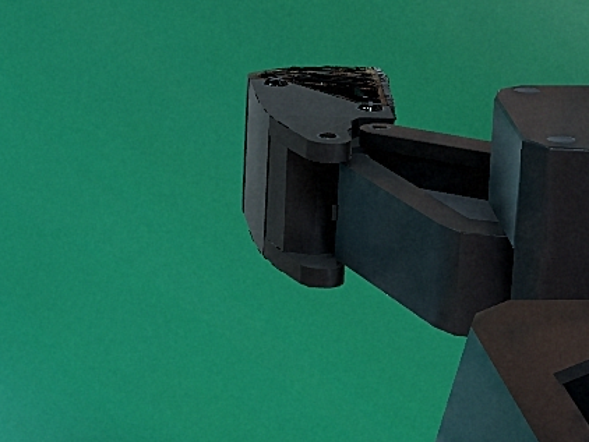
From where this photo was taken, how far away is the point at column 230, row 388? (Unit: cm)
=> It's 79.4 centimetres away.
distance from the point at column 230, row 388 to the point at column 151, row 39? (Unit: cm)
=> It comes to 14.5 centimetres.
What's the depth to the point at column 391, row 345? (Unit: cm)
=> About 83.2 centimetres from the camera.
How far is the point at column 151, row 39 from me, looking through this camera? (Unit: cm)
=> It's about 89.4 centimetres away.
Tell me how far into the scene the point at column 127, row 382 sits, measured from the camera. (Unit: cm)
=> Looks like 78.0 centimetres.
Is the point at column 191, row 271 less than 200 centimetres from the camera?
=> yes
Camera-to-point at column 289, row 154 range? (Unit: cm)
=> 51.3 centimetres.
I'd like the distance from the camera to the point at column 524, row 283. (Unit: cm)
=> Looks like 45.6 centimetres.
